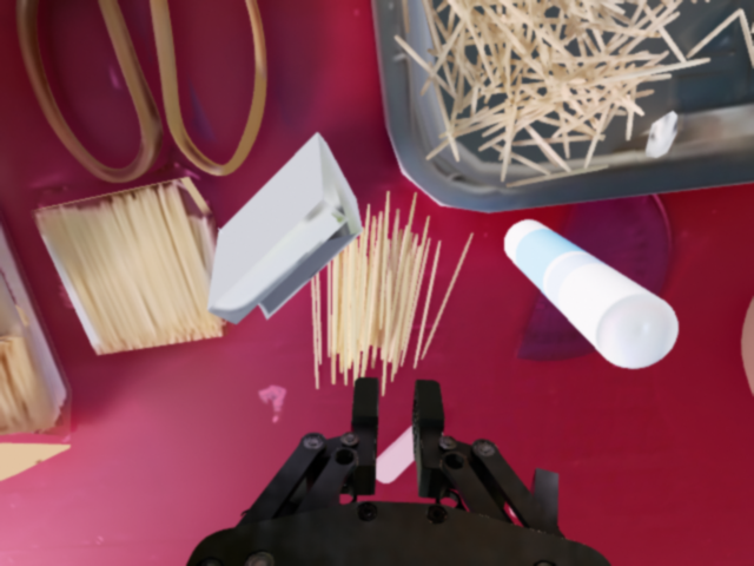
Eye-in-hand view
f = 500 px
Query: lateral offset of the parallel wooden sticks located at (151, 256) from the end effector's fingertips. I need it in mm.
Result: Left: 107 mm.
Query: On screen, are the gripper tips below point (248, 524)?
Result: No.
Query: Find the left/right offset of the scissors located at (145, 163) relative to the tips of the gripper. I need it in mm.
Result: Left: 105 mm.
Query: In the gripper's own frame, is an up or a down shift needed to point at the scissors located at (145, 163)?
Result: Up.
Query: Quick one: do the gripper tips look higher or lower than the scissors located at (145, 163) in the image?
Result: Lower.
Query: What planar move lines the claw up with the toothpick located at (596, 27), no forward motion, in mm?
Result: Right: 76 mm; up: 109 mm.
